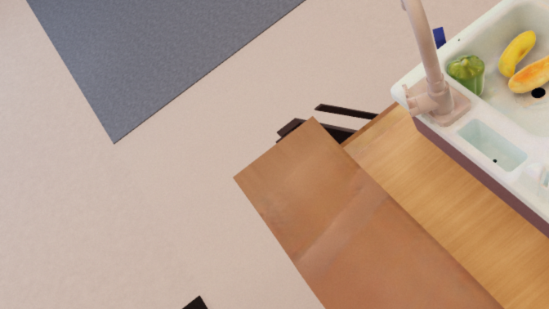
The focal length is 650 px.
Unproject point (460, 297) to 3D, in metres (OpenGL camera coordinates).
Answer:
(0.203, -0.155, -0.708)

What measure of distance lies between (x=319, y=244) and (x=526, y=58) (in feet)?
1.342

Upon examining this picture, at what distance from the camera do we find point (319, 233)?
0.823m

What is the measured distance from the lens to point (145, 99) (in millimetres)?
2425

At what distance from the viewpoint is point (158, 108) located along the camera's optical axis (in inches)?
93.18

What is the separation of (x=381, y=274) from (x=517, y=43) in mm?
397

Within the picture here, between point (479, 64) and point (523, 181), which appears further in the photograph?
point (479, 64)

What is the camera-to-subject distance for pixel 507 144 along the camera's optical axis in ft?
2.636

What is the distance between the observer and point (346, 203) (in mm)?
833

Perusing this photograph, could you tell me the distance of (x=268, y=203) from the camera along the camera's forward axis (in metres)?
0.880

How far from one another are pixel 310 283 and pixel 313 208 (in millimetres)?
107

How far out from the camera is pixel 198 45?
2498 mm

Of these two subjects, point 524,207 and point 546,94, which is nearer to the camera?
point 524,207

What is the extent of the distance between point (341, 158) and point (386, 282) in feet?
0.640

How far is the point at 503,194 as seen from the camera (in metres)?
0.813

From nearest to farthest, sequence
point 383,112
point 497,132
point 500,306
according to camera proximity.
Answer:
1. point 500,306
2. point 497,132
3. point 383,112

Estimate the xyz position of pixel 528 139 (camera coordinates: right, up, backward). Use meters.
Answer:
(0.307, 0.018, -0.786)
